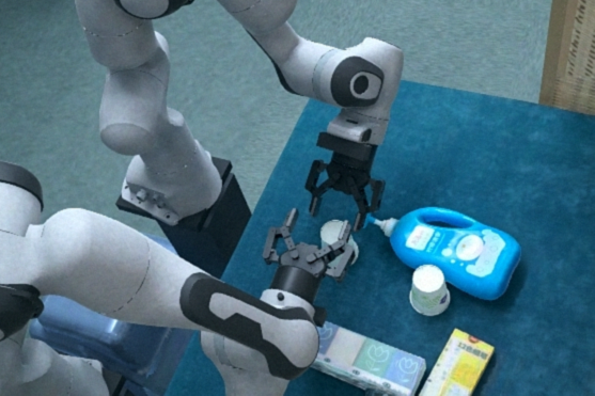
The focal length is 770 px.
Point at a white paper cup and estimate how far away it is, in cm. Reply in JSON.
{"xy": [428, 282], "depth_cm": 135.2}
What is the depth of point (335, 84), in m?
1.27
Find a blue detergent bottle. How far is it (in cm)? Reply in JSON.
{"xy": [487, 262], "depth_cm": 136.3}
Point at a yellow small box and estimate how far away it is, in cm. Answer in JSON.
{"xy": [454, 377], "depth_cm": 131.0}
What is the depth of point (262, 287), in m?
1.50
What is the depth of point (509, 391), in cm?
129.9
